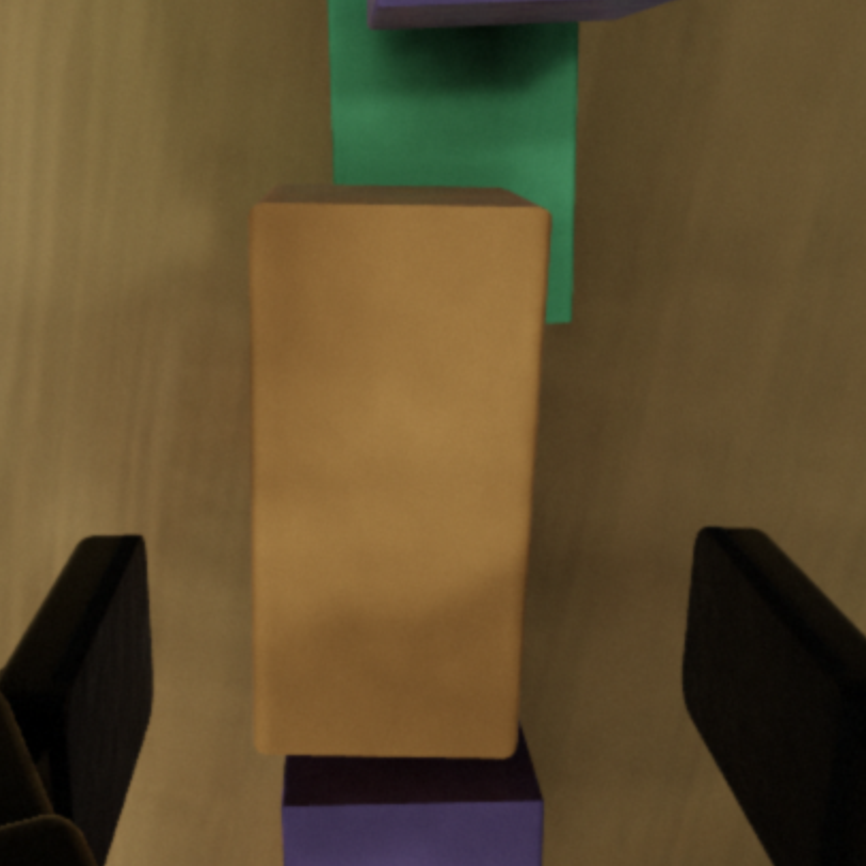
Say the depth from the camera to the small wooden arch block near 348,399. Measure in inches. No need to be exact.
Approximately 6 in
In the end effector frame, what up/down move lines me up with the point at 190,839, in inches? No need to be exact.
Down: 5 in
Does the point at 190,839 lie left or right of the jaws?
Left
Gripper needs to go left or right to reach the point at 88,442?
Left
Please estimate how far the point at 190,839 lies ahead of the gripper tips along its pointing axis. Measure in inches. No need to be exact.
Approximately 5 in
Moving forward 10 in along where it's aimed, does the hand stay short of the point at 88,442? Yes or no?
No
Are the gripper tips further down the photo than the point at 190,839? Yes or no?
No
